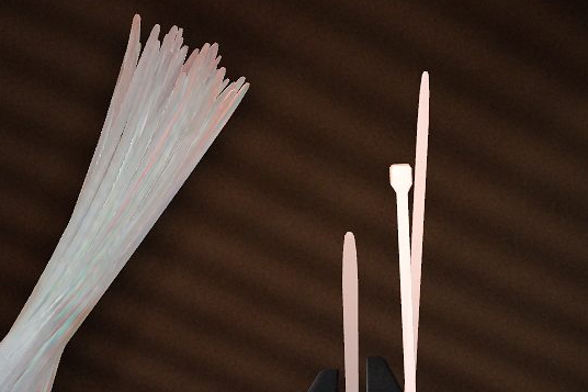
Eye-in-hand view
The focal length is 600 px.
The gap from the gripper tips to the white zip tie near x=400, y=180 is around 4cm.
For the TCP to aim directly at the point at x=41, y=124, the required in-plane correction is 7cm left and 4cm up.
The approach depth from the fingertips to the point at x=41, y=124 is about 3cm.
